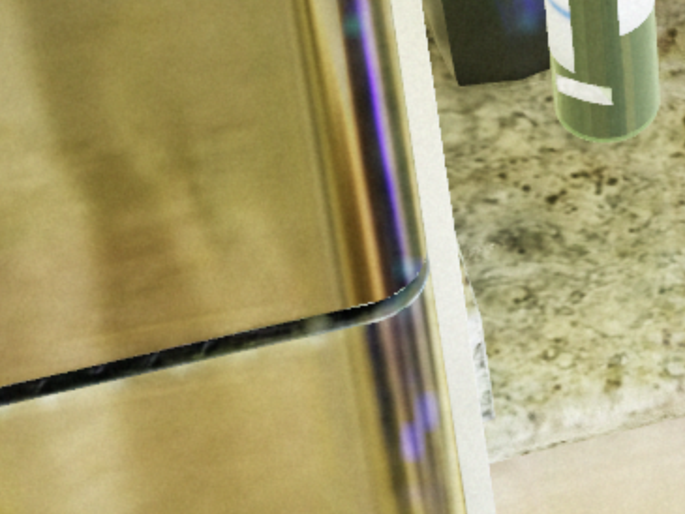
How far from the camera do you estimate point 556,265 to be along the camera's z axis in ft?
9.54

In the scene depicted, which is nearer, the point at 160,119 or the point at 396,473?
the point at 160,119

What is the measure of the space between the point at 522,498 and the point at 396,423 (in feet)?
1.31

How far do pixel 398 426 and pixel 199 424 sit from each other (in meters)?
0.12

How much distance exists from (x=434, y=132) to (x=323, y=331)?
0.14 m

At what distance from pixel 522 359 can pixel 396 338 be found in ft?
1.22

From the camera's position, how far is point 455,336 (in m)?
2.64

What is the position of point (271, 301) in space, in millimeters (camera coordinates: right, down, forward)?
(-41, 25, 2447)

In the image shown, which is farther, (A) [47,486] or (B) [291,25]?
(A) [47,486]

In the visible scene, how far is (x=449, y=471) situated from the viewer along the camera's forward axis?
8.590 feet

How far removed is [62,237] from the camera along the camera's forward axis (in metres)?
2.37

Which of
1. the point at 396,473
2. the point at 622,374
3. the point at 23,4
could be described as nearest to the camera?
the point at 23,4

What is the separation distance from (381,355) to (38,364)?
0.21 m

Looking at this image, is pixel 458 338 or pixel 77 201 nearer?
pixel 77 201

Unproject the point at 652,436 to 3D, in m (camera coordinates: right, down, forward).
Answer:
(0.213, 0.123, 2.914)

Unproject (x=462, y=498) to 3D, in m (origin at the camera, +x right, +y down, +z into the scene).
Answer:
(0.075, 0.151, 2.661)

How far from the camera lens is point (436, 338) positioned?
253.6 centimetres

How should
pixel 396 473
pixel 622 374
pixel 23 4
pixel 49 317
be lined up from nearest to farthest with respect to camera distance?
pixel 23 4
pixel 49 317
pixel 396 473
pixel 622 374

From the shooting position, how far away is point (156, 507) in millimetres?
2563

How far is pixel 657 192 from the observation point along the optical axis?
2.94m

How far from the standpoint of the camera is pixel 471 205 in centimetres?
295.4

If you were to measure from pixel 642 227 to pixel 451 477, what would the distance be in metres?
0.36

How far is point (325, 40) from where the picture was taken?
2.30 metres
